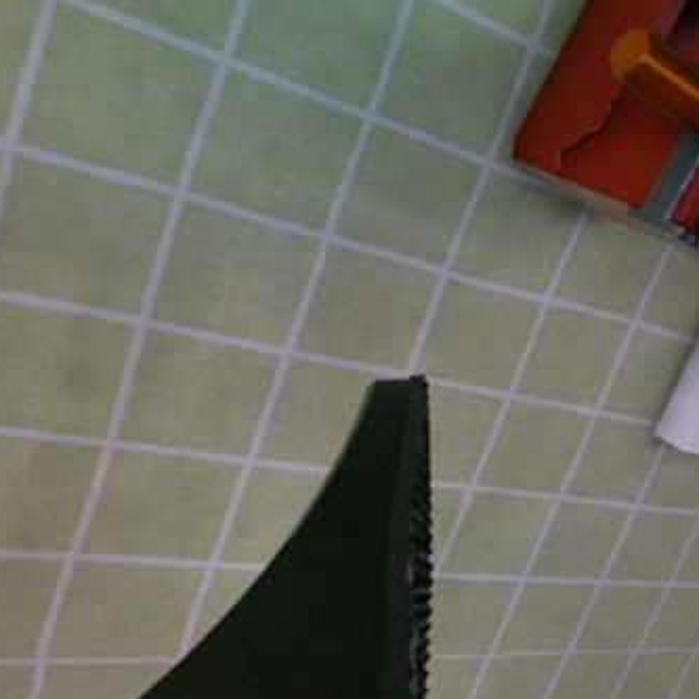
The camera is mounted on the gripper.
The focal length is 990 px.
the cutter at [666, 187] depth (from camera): 268 mm.
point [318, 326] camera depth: 321 mm.
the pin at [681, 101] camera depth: 252 mm.
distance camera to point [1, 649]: 315 mm.
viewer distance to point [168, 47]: 268 mm.
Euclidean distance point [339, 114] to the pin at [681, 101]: 100 mm.
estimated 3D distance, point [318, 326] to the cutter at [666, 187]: 117 mm.
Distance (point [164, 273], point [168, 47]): 63 mm.
